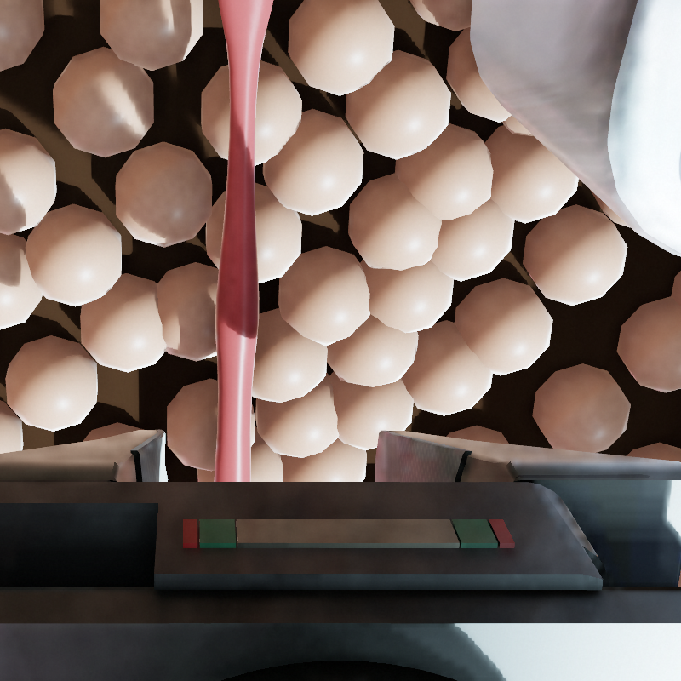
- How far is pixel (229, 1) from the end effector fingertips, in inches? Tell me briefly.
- The distance from the fingertips to pixel (229, 1) is 3.2 in.
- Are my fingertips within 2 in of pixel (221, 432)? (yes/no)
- Yes
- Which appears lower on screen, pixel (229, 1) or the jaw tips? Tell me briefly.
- In the image, the jaw tips appear lower than pixel (229, 1).
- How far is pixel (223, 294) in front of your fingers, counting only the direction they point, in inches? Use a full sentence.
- The forward offset of pixel (223, 294) from the gripper's fingertips along the gripper's axis is 0.7 in.
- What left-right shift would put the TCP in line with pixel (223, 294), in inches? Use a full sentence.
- For the fingers to line up with pixel (223, 294), the hand should shift 0.3 in to the left.
